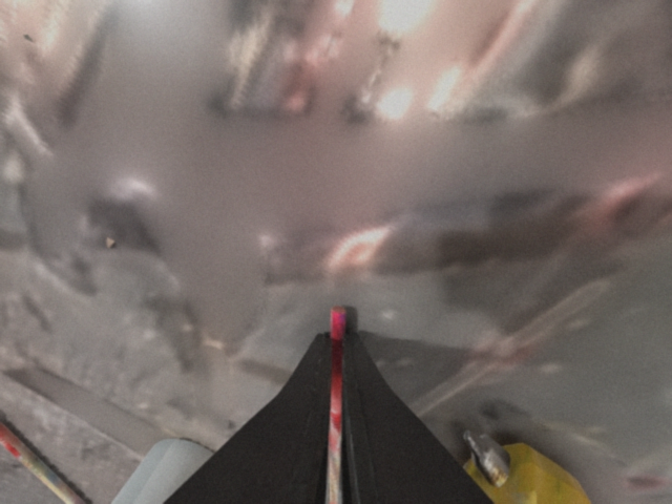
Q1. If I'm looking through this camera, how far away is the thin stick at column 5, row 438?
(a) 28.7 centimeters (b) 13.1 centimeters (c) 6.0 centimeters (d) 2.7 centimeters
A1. b

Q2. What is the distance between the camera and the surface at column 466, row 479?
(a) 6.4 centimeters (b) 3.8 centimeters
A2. b

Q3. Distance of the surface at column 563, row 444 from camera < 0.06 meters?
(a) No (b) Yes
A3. a

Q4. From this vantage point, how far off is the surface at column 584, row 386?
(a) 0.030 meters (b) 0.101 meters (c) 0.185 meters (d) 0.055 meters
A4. b

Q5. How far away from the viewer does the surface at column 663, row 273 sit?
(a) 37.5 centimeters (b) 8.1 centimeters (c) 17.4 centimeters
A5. b

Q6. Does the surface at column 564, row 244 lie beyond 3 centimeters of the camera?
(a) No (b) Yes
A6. b

